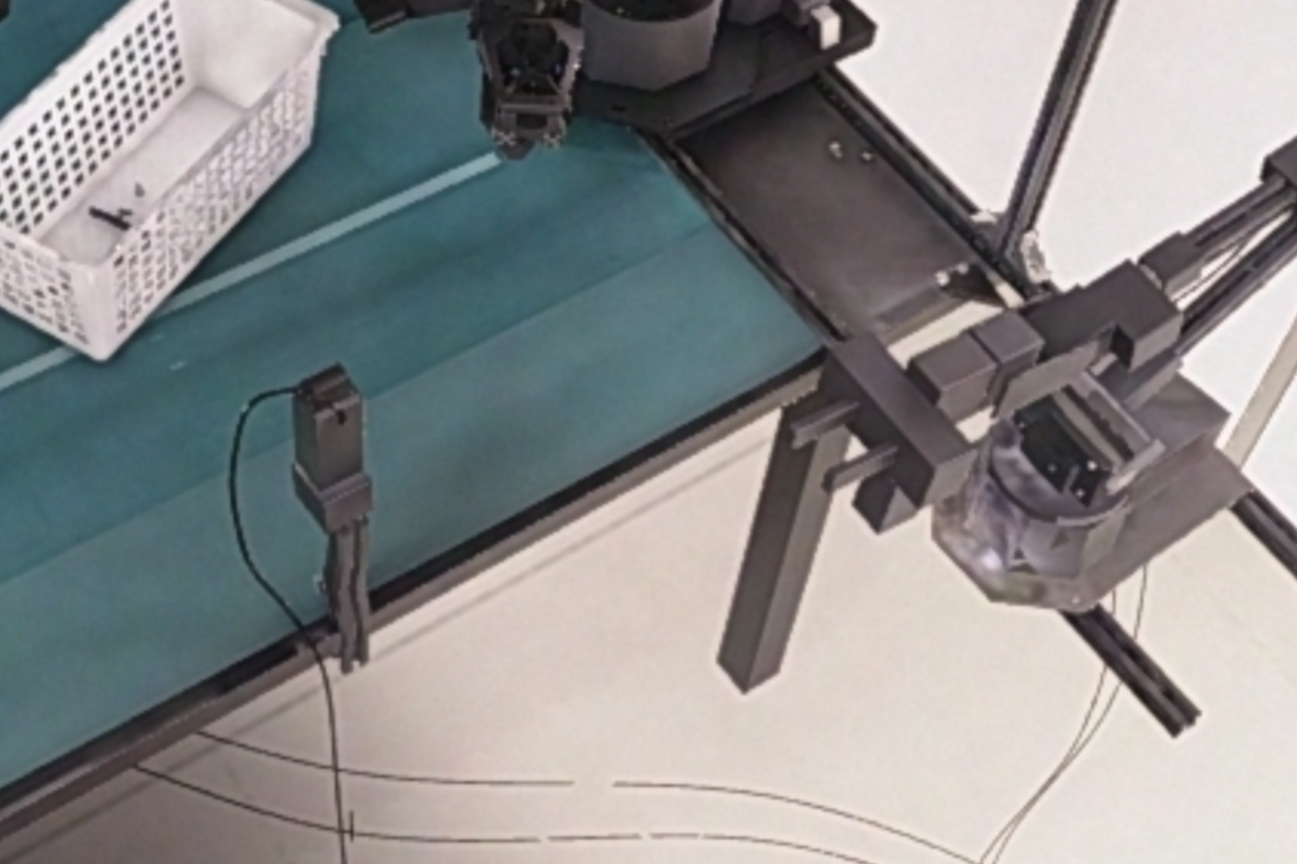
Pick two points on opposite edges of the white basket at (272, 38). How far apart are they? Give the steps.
Physical span: about 17.0 cm
Edges: (62, 64), (231, 224)
Span in the image = sqrt((231 - 62)^2 + (224 - 64)^2) = 233 px
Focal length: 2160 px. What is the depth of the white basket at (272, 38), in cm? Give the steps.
Distance from the camera = focal length * physical span / span in the image = 2160 * 17.0 / 233 = 157.6 cm
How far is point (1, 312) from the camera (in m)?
1.569
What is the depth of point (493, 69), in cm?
138.9
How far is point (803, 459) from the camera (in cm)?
192.5
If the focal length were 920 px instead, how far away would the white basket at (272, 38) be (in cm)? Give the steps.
Distance from the camera = focal length * physical span / span in the image = 920 * 17.0 / 233 = 67.1 cm
